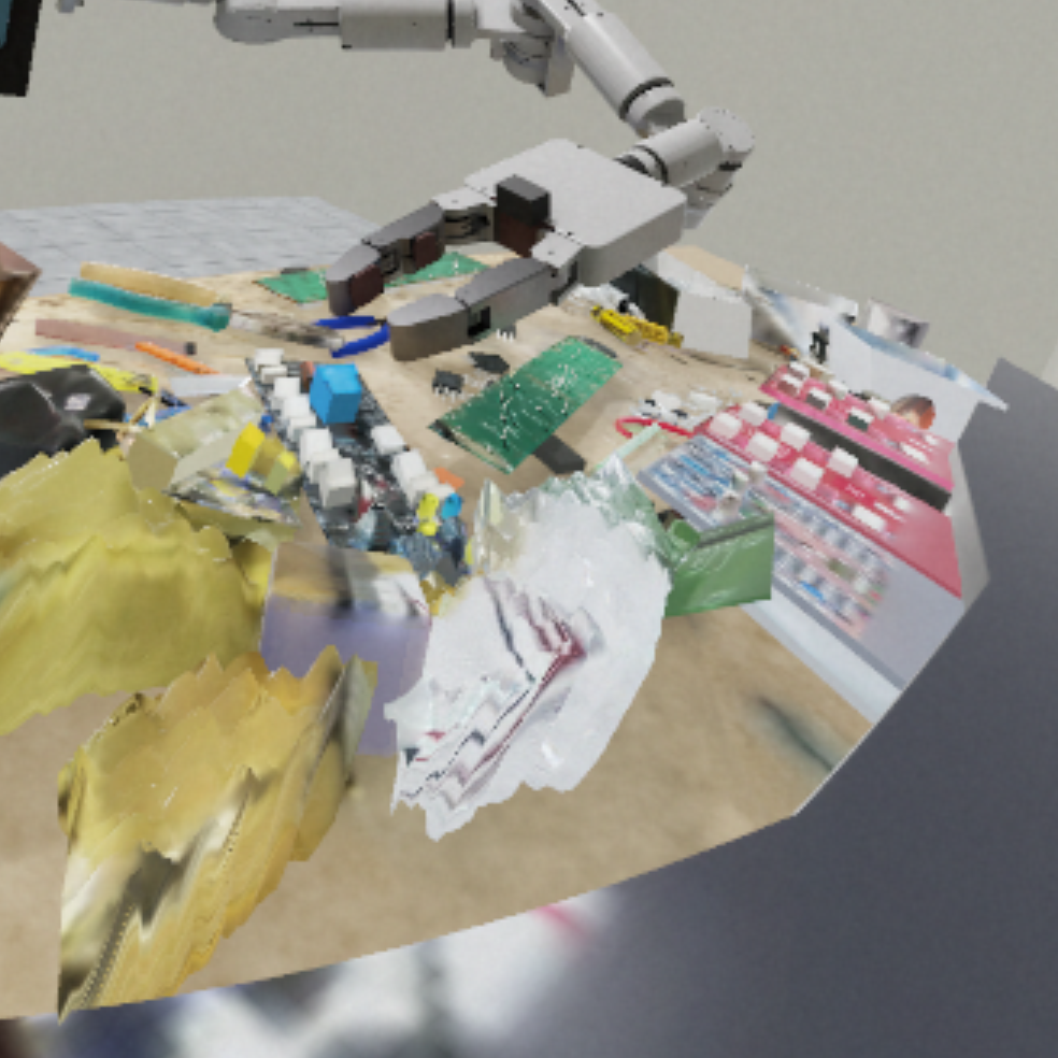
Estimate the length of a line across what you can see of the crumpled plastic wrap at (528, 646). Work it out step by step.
Actual size ≈ 7.2 cm
Opposite edges: (438, 605), (635, 694)
Size in the image = √((635 - 438)² + (694 - 605)²) = 216 px
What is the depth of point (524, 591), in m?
0.290
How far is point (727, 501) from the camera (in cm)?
47.0
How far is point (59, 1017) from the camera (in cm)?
13.9
